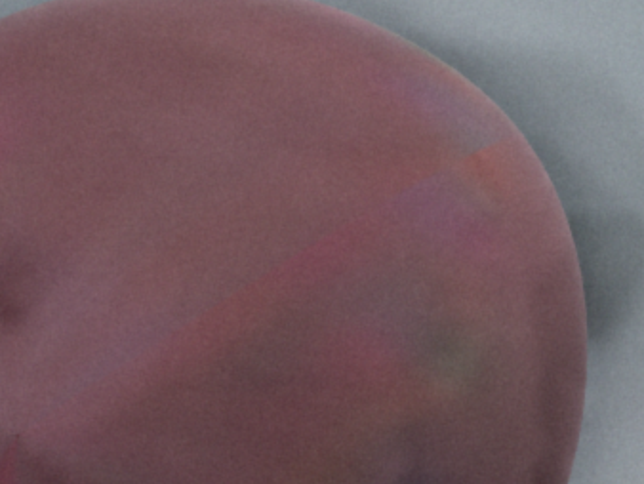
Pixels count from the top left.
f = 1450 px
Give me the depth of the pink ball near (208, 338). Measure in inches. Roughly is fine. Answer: The depth is 4 inches.
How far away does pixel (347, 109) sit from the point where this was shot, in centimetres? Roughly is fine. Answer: Maybe 10 centimetres.
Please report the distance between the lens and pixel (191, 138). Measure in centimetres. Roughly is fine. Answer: It's roughly 10 centimetres from the lens.
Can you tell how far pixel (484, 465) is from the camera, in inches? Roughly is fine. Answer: It's 4 inches away.
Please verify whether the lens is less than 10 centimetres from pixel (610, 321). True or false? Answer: false
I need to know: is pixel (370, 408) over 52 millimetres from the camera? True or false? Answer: true
